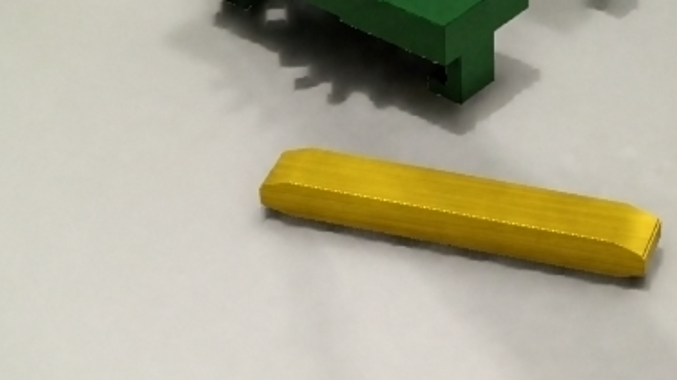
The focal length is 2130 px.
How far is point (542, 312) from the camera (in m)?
0.405
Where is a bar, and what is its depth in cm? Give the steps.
Location: (305, 187)
Edges: (268, 175), (656, 246)
Size in pixels = √((656 - 268)² + (246 - 175)²) = 394 px
Real size ≈ 8.0 cm
Depth = focal length · real size / size in pixels = 2130 · 8.0 / 394 = 43.2 cm
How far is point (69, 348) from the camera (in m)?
0.404
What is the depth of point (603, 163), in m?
0.440
